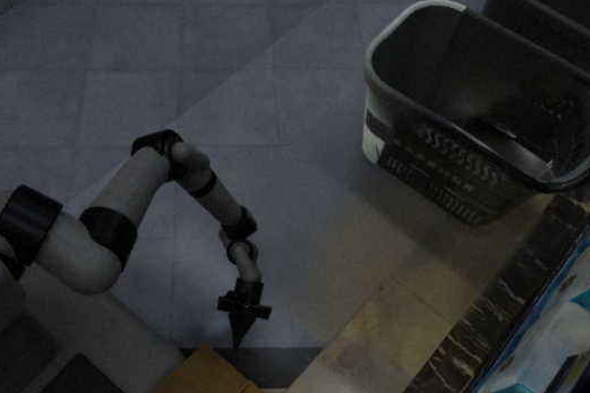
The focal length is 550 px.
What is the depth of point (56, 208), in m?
0.733
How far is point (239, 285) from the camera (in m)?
1.131
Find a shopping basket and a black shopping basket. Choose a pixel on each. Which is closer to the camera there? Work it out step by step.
Shopping basket: at (582, 14), depth ≈ 168.1 cm
Black shopping basket: at (462, 72), depth ≈ 149.6 cm
Depths: 149.6 < 168.1
Closer: black shopping basket
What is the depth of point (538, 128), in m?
1.442
